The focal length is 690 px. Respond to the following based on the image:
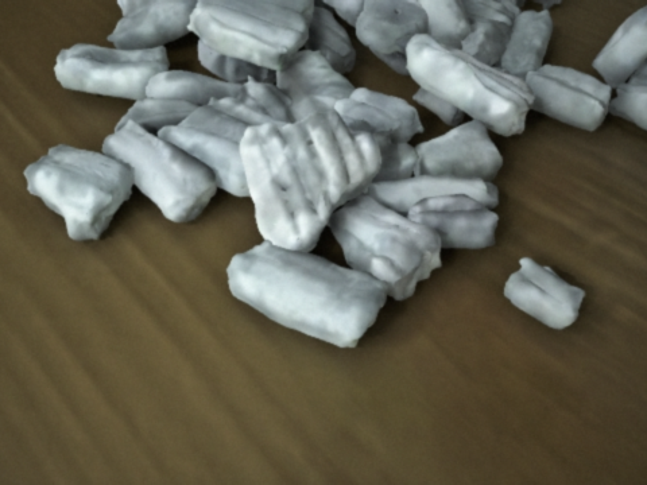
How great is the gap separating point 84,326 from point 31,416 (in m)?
0.02

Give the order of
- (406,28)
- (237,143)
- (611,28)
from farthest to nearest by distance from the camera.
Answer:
(611,28) > (406,28) > (237,143)

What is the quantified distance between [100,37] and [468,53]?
4.53 inches

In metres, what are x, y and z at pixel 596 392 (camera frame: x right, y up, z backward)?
(0.052, -0.029, -0.134)

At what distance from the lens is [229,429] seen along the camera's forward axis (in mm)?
128

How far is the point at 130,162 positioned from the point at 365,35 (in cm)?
7.5

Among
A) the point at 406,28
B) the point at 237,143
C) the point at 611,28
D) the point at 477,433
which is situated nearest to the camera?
the point at 477,433

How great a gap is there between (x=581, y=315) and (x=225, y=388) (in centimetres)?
7.5

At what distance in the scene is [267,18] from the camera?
0.19 m

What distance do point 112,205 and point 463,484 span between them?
97 mm

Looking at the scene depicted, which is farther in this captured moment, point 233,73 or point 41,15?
point 41,15

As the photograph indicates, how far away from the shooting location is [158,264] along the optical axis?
15.5 centimetres

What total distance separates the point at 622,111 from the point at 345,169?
0.08 meters

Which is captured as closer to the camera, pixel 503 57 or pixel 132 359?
pixel 132 359

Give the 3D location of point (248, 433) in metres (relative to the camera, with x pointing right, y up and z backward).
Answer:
(-0.014, -0.036, -0.128)

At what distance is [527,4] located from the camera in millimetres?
228

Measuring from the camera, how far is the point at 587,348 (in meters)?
0.14

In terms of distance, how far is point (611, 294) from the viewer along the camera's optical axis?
0.15 metres

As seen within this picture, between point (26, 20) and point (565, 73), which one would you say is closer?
point (565, 73)

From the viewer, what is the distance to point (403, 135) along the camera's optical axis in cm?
17.7

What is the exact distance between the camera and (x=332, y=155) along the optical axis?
0.15 meters

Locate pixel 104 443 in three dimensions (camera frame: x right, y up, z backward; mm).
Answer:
(-41, -37, -126)

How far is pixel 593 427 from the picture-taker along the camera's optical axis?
12.9cm
